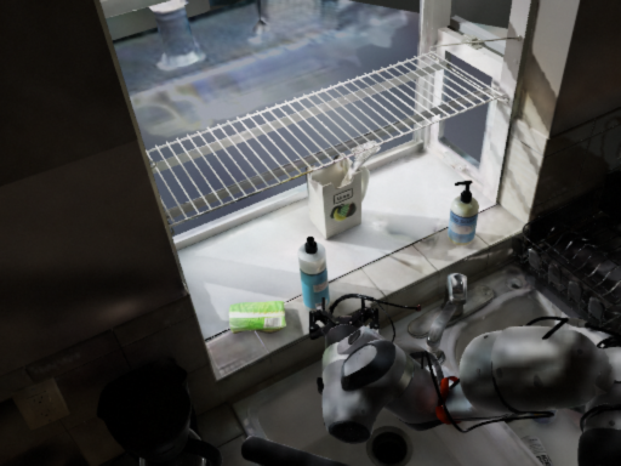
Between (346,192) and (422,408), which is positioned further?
(346,192)

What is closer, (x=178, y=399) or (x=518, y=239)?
(x=178, y=399)

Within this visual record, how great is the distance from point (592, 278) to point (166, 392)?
40.65 inches

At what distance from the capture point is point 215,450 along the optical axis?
112.6 centimetres

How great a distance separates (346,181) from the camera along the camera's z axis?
1.520m

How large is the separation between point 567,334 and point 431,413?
1.079 feet

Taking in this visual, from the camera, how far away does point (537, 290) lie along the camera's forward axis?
59.11 inches

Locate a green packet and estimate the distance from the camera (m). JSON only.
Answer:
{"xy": [267, 316], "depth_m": 1.387}

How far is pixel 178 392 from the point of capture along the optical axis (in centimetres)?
108.4

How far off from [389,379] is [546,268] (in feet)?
2.518

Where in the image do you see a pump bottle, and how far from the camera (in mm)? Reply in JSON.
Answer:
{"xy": [468, 216], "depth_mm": 1460}

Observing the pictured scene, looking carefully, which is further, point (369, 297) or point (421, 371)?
point (369, 297)

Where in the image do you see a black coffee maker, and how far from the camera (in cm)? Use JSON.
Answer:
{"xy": [152, 428], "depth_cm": 103.2}

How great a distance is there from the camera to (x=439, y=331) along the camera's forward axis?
122.4 cm

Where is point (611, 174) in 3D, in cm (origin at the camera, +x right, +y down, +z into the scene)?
(78.9, -15.4, 159.5)

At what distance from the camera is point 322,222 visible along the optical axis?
156.2 cm

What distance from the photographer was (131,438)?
1.023 metres

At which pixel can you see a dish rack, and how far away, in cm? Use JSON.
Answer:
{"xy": [575, 206], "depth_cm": 160.0}

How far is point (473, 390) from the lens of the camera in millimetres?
813

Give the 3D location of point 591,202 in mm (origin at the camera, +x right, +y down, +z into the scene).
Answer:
(750, -83, 1626)

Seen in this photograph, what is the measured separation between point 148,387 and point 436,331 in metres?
0.564
